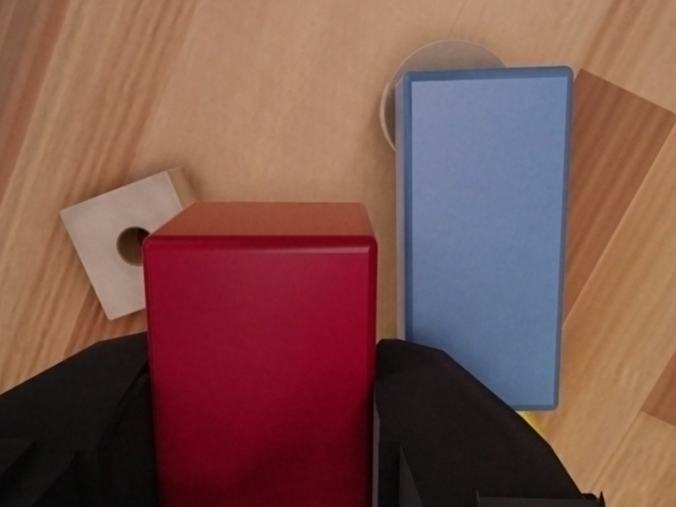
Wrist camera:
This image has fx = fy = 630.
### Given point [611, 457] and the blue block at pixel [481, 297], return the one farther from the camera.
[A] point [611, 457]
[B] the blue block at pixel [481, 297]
A

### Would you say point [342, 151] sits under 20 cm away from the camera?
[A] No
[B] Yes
B

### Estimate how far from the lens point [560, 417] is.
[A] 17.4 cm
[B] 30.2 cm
A

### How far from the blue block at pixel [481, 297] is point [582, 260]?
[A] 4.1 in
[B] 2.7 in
B

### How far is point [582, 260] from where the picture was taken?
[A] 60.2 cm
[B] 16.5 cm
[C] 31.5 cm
B

